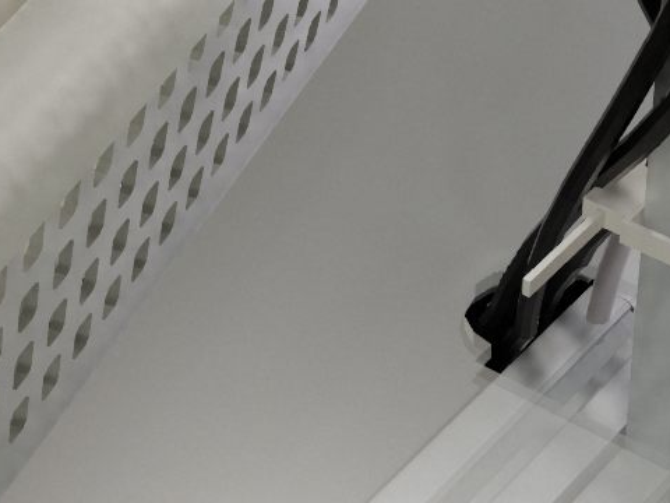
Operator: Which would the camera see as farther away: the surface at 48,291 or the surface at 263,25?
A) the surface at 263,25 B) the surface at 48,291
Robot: A)
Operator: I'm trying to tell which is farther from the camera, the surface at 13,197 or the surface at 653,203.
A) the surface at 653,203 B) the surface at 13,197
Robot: A)
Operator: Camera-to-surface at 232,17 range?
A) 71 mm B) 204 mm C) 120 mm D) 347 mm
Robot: D)
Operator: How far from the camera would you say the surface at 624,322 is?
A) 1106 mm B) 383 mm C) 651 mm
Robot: B)
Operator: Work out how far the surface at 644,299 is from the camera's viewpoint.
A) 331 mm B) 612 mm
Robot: A)
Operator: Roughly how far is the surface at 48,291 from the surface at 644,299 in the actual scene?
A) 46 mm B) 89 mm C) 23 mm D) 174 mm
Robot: B)
